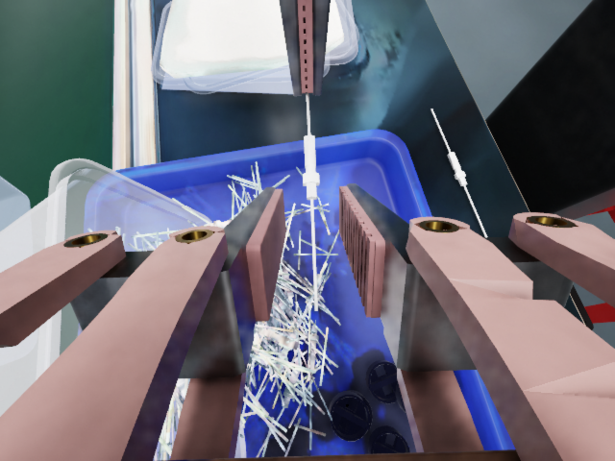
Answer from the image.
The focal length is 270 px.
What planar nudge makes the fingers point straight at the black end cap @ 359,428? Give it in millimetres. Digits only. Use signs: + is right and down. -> (32, 150)
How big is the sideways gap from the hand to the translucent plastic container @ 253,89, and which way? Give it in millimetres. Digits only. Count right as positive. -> -57
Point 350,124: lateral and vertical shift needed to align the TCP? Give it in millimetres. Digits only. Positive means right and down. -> (41, -36)
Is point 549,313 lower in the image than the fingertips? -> yes
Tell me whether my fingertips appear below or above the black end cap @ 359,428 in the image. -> above
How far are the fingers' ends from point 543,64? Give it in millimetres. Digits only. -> 296
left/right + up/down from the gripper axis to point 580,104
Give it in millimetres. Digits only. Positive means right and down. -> (228, -51)
